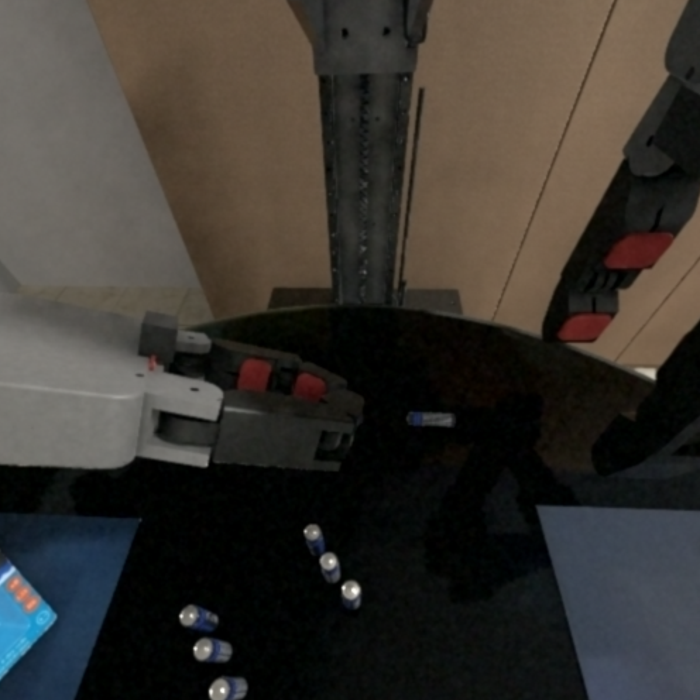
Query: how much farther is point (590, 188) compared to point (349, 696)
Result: roughly 0.704 metres
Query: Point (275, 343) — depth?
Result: roughly 0.490 metres
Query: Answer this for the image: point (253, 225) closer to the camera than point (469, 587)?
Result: no
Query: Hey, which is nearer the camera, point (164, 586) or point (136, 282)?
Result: point (164, 586)
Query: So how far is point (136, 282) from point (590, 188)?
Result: roughly 1.760 metres
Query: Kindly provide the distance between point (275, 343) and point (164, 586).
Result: roughly 0.295 metres
